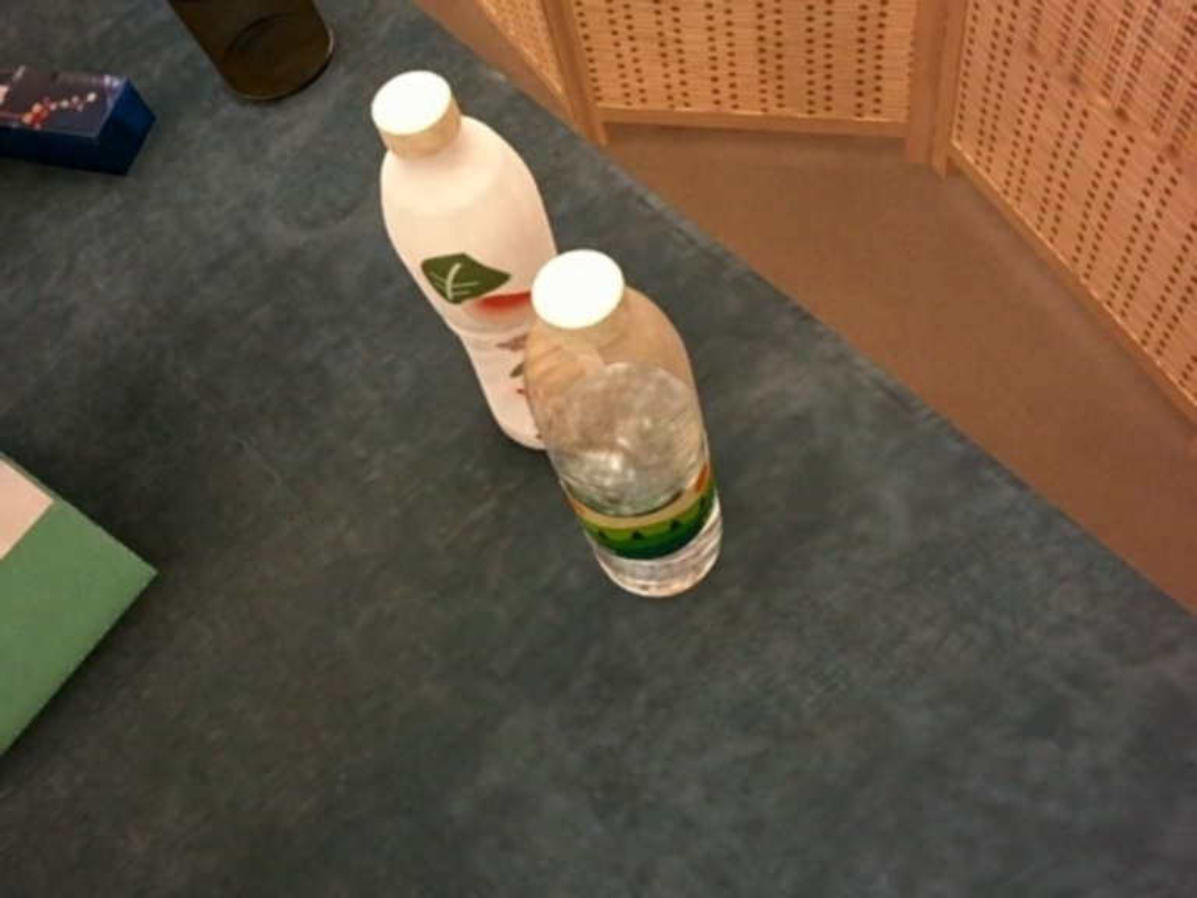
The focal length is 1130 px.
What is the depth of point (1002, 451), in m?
1.351
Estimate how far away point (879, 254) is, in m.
1.505
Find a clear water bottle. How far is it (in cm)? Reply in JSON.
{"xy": [594, 421], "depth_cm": 39.6}
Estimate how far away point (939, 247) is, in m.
1.493
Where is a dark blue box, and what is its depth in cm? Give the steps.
Pixel: (31, 102)
Opposite edges: (69, 168), (79, 73)
Size in the image = √((79 − 69)² + (168 − 73)²) = 96 px
Real size ≈ 6.3 cm
Depth = focal length × real size ÷ size in the image = 1130 × 6.3 ÷ 96 = 74.2 cm
